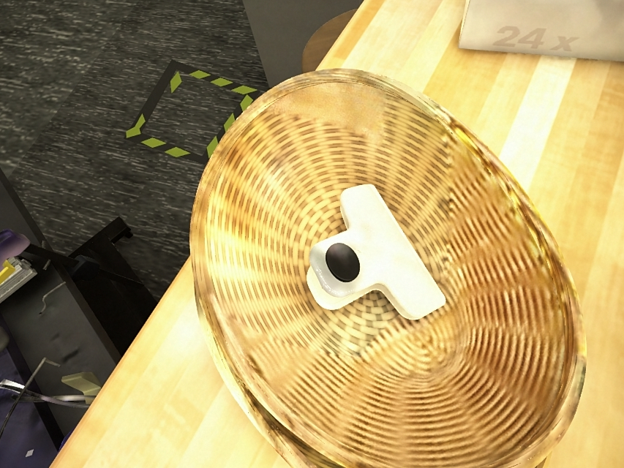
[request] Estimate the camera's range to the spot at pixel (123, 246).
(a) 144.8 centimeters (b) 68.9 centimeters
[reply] a
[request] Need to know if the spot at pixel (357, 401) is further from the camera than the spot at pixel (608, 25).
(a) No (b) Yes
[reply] a
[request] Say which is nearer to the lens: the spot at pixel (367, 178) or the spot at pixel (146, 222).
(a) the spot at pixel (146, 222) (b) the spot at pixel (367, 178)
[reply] b
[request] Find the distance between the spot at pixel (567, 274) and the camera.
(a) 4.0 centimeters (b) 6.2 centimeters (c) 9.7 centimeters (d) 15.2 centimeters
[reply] d
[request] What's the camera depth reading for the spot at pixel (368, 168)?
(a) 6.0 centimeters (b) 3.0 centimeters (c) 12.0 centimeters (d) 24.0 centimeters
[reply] d
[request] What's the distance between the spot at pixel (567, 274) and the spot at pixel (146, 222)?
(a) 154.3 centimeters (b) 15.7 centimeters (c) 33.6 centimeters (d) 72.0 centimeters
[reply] a
